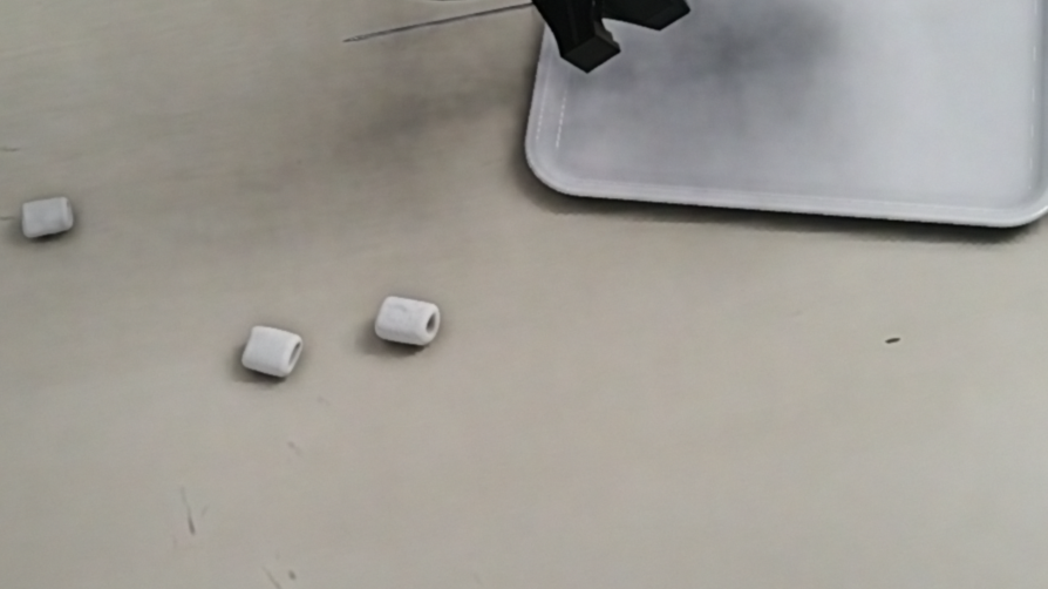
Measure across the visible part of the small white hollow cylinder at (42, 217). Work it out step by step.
Physical span: about 2.6 cm
Endpoints: (22, 221), (72, 212)
Apparent span = sqrt((72 - 22)^2 + (221 - 212)^2) = 51 px
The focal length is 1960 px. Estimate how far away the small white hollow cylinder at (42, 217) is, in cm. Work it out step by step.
Distance = focal length * physical span / apparent span = 1960 * 2.6 / 51 = 99.9 cm
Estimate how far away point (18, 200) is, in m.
1.015
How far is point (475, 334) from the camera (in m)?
0.939
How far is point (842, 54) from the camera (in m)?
0.988
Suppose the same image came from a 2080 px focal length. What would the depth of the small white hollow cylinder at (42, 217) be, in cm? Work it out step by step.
Distance = focal length * physical span / apparent span = 2080 * 2.6 / 51 = 106.0 cm
